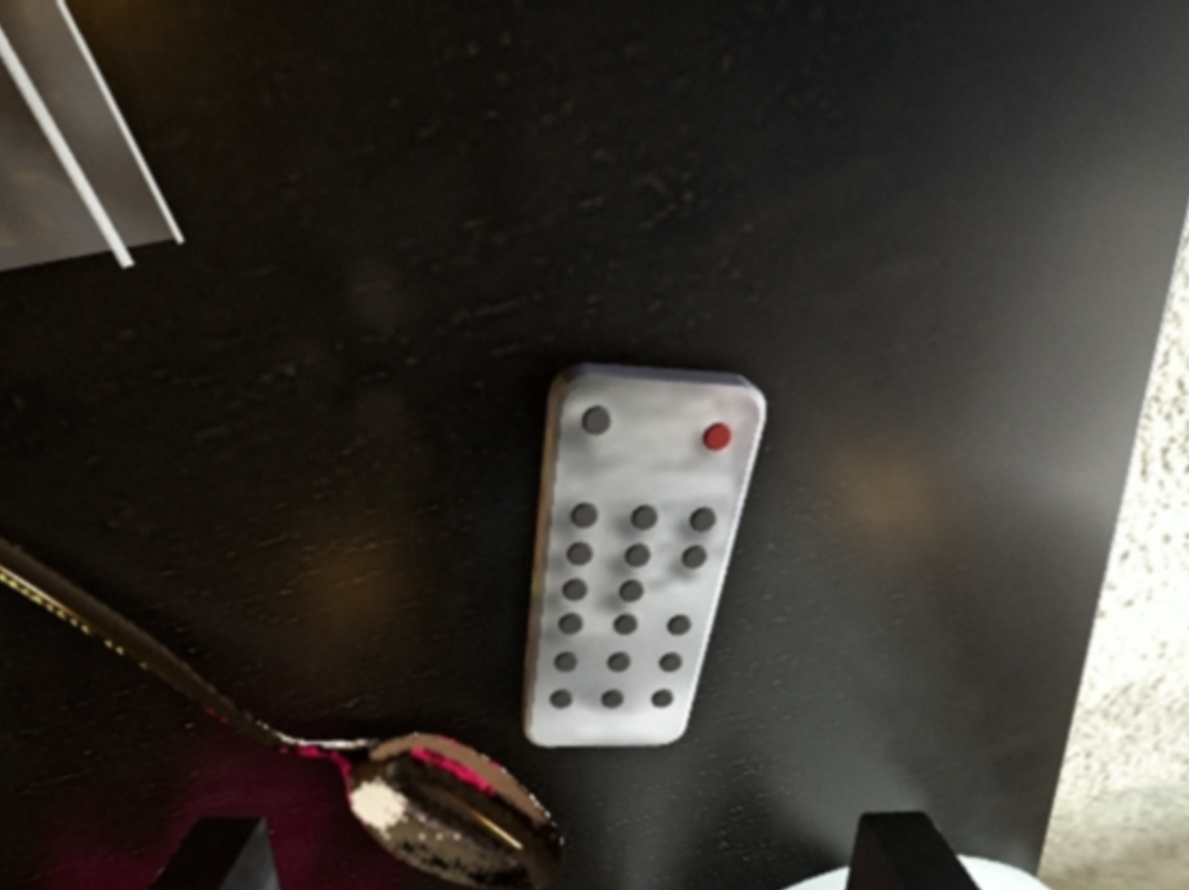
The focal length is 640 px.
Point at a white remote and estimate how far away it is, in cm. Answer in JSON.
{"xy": [668, 430], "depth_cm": 12.7}
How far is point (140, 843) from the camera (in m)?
0.183
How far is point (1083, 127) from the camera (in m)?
0.117
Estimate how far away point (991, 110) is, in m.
0.114
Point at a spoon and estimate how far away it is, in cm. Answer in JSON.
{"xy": [415, 801], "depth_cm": 18.1}
